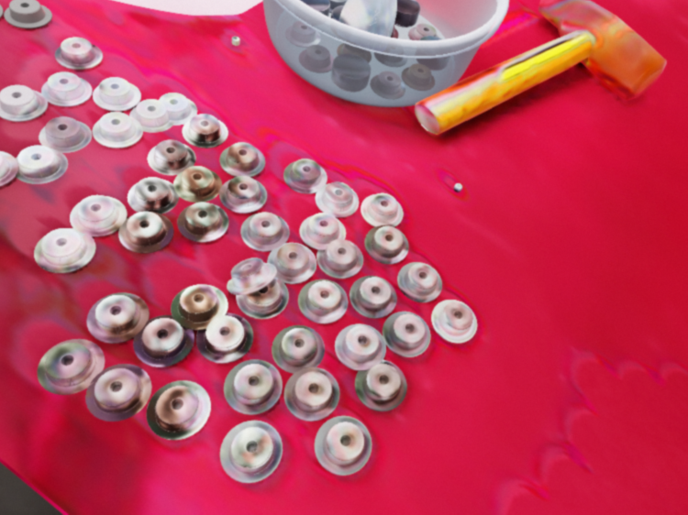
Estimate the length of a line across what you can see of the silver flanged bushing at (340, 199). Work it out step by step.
Real size ≈ 3.3 cm
Edge pixels: (315, 199), (358, 199)
Size in the image = 358 − 315 = 43 px
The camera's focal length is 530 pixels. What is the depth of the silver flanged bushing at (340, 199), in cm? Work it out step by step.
Distance from the camera = focal length × real size ÷ size in the image = 530 × 3.3 ÷ 43 = 40.7 cm
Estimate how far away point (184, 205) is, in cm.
37.9
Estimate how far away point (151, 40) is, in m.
0.463
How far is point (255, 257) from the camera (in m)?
0.370
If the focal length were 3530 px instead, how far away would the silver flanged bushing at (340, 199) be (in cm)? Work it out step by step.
Distance from the camera = focal length × real size ÷ size in the image = 3530 × 3.3 ÷ 43 = 270.9 cm
